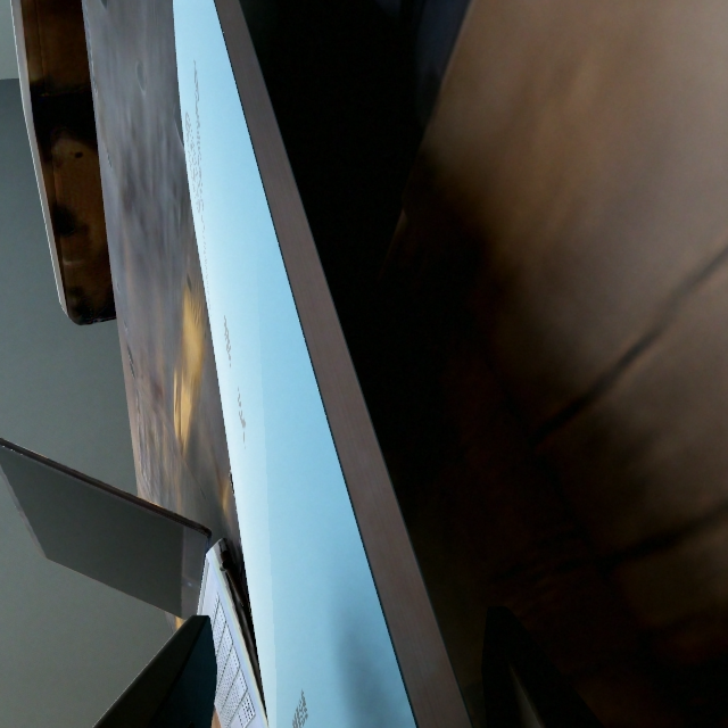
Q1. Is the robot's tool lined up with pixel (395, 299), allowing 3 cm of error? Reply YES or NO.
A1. YES

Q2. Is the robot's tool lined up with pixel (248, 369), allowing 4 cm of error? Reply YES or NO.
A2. YES

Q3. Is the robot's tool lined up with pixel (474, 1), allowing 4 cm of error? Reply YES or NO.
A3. NO

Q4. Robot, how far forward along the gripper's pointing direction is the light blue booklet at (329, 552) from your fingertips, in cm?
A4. Approx. 0.8 cm

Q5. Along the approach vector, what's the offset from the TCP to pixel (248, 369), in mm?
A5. Approx. 90 mm

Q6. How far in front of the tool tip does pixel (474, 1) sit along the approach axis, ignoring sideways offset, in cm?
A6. Approx. 9.3 cm

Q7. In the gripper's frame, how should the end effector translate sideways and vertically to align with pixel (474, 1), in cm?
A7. Right by 2.7 cm / up by 8.8 cm

